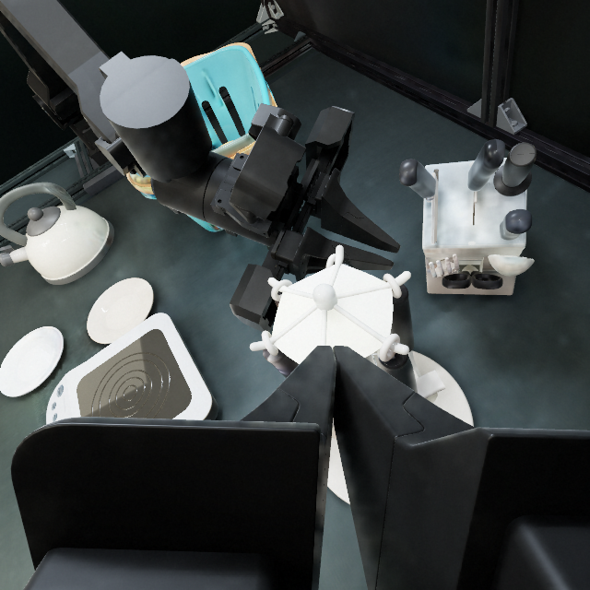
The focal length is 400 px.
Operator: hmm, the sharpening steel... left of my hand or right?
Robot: For the sharpening steel, it's right.
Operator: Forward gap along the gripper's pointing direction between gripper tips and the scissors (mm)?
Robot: Around 192 mm to go.
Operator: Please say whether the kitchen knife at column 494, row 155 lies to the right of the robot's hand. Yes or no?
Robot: yes
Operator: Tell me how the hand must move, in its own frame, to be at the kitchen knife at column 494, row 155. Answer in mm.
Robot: You'd move 105 mm right, 56 mm up and 150 mm forward.
